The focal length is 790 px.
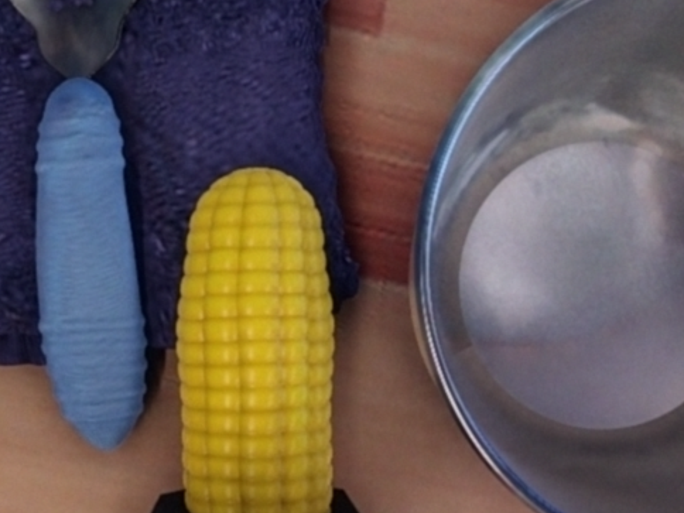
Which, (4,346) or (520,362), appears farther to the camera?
(520,362)

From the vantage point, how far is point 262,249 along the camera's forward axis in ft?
0.51

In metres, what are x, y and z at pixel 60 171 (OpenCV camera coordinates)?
(-0.061, -0.018, 0.168)

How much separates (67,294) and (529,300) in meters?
0.11

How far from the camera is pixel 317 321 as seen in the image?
15.9 cm

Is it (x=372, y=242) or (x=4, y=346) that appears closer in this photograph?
(x=4, y=346)

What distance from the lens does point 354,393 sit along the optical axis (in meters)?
0.19

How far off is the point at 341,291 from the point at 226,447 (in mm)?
50

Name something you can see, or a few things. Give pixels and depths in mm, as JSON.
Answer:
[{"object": "silver metal pot", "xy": [628, 156], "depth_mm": 211}, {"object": "yellow corn cob", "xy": [250, 447], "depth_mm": 150}]

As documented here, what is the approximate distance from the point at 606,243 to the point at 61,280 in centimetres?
13.2

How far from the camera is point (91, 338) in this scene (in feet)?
0.55

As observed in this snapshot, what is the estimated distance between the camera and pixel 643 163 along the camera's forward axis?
0.695 ft

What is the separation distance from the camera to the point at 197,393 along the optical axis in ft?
0.51

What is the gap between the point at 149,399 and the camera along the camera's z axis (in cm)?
18.4

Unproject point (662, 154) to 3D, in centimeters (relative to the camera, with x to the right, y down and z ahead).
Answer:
(7.8, -2.4, 21.3)

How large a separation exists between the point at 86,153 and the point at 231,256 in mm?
43

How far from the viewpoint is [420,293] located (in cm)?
15.1
